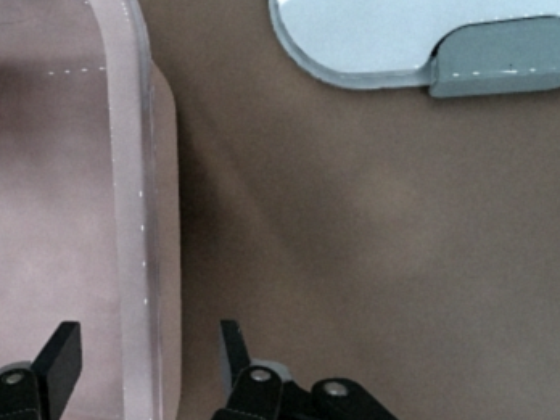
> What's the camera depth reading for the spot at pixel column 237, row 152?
Estimated at 27.1 centimetres.
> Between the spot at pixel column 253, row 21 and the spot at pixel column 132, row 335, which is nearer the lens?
That's the spot at pixel column 132, row 335.
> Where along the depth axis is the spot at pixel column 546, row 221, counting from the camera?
It's 28.3 centimetres away.
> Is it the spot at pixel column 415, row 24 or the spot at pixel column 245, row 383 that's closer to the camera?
Pretty sure it's the spot at pixel column 245, row 383.
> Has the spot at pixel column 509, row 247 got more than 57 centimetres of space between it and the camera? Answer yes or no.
no
